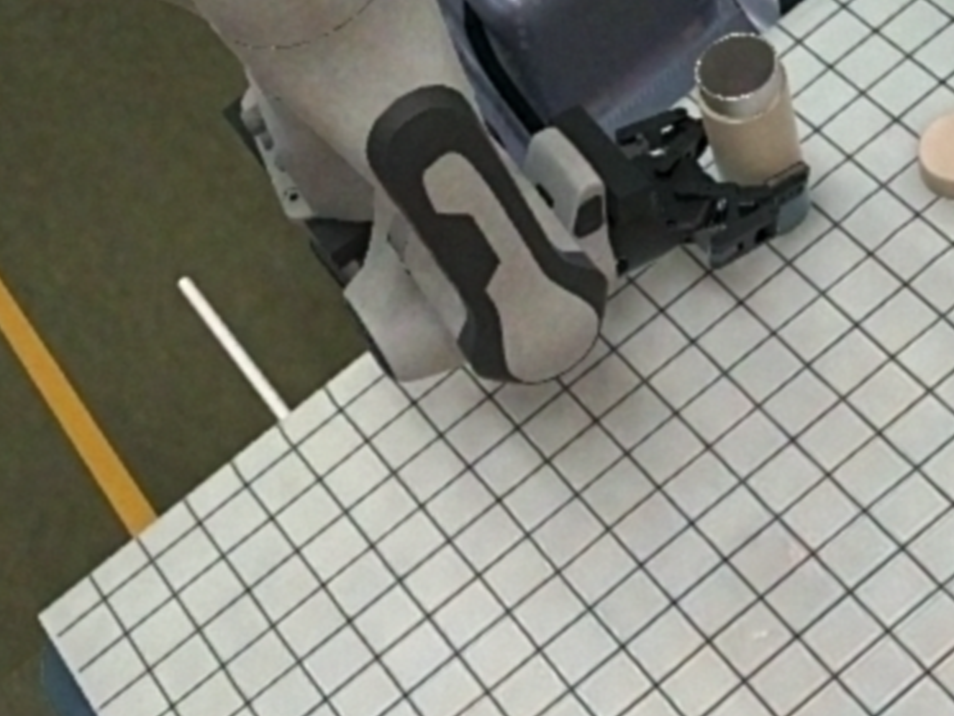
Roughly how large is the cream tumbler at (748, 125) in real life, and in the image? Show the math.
True span ≈ 11.0 cm
Opposite edges: (730, 33), (761, 184)
Span in pixels = √((761 - 730)² + (184 - 33)²) = 154 px
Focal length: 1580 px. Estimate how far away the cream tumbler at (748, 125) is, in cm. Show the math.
Depth = focal length · true span / span in pixels = 1580 · 11.0 / 154 = 112.9 cm
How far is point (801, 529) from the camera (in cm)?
109.7
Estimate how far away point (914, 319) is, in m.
1.14
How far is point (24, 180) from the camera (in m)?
2.45
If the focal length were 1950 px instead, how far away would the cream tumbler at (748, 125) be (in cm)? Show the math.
Depth = focal length · true span / span in pixels = 1950 · 11.0 / 154 = 139.3 cm
